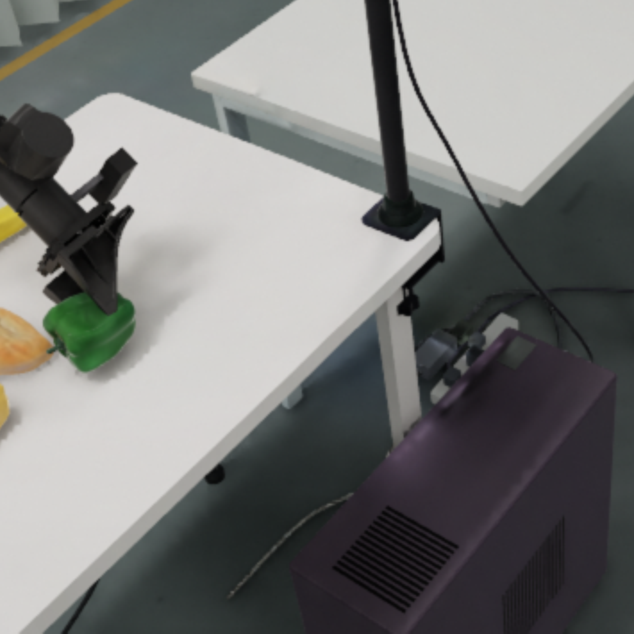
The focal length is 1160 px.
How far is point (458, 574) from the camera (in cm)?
139.1
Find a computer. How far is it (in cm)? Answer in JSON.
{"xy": [427, 556], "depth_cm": 141.2}
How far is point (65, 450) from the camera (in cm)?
117.4
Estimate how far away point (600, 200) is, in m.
2.617
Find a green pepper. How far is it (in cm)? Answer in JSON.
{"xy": [79, 315], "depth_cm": 123.2}
